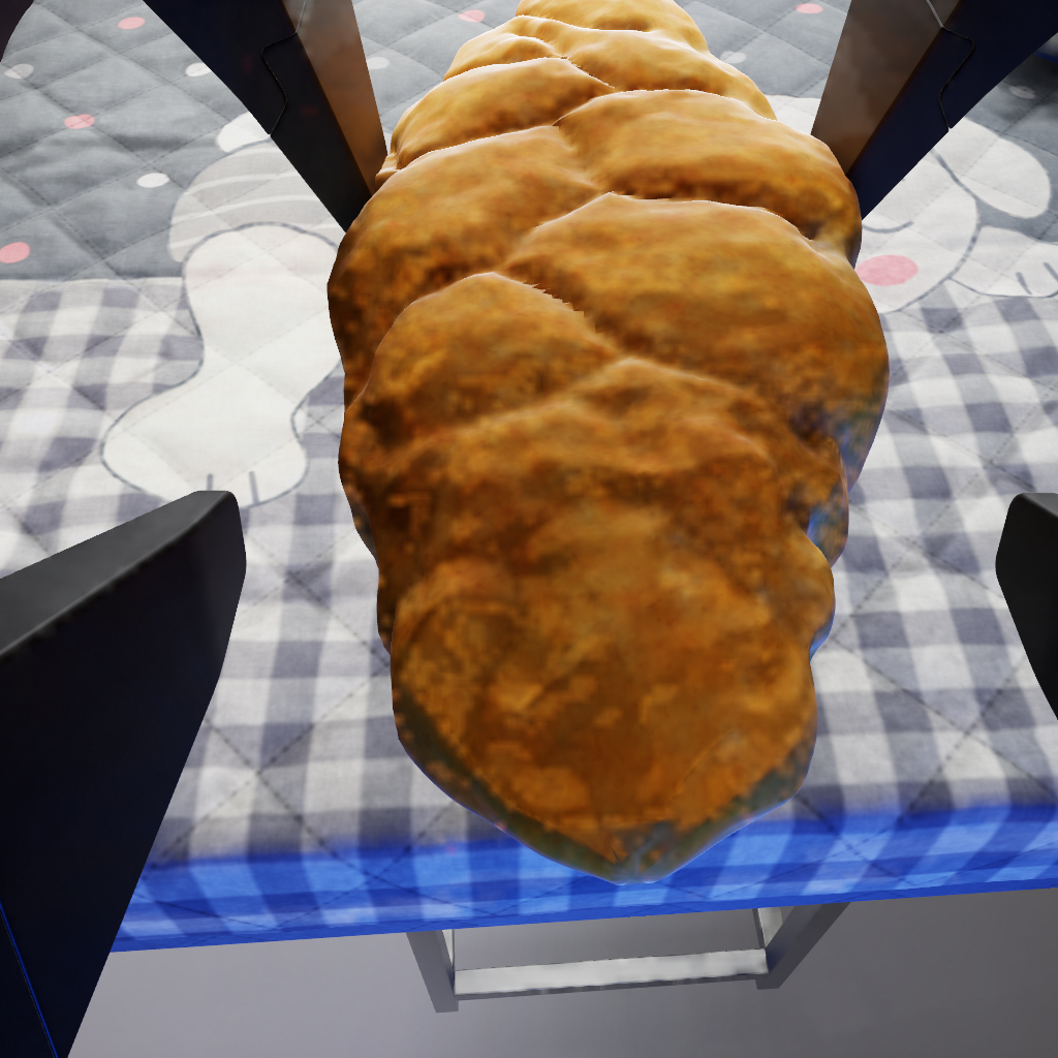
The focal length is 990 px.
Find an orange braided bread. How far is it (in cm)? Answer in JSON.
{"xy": [586, 199], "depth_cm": 14.9}
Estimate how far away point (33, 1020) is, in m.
0.08
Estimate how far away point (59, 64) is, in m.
0.36
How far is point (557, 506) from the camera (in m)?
0.11
